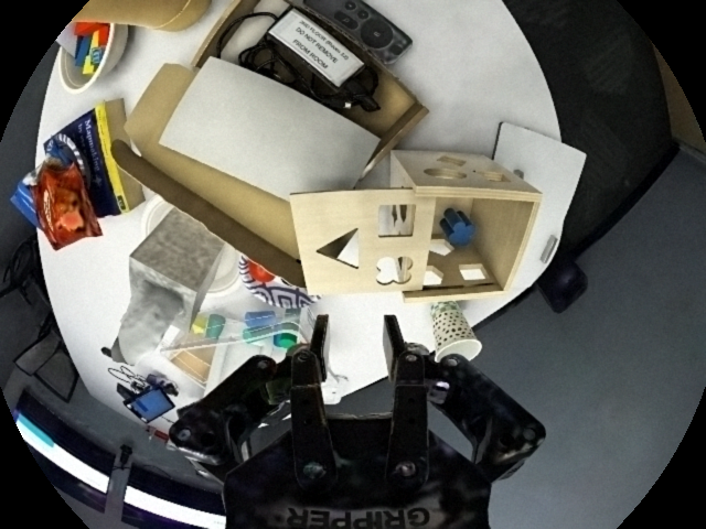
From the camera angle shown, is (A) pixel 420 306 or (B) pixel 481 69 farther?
(A) pixel 420 306

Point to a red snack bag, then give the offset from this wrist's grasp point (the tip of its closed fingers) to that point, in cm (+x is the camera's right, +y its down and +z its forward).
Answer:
(74,214), offset (-41.9, -11.5, 6.0)

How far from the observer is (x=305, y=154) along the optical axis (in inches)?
10.26

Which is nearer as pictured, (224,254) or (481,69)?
(481,69)

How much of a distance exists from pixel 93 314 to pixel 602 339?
2356mm

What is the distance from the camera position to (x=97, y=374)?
3.045 feet

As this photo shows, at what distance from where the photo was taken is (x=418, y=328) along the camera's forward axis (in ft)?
1.793

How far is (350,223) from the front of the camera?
0.778 feet

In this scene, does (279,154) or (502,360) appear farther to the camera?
(502,360)

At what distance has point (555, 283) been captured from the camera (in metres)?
1.188

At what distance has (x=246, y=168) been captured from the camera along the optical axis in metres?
0.250

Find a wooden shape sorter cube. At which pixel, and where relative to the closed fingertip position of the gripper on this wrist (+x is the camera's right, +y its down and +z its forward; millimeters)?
(314, 219), offset (-37, -81, 78)

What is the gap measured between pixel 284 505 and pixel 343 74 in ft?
1.012

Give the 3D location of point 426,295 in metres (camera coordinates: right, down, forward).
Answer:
(0.084, 0.036, 0.284)

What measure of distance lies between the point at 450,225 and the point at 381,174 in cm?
12.1

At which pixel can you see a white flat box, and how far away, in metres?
[271, 143], 0.248 metres

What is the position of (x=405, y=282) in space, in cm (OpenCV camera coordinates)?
(5.9, 2.1, 28.6)

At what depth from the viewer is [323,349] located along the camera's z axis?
122 mm

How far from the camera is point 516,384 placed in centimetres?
123.3

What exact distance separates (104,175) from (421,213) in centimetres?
47.2
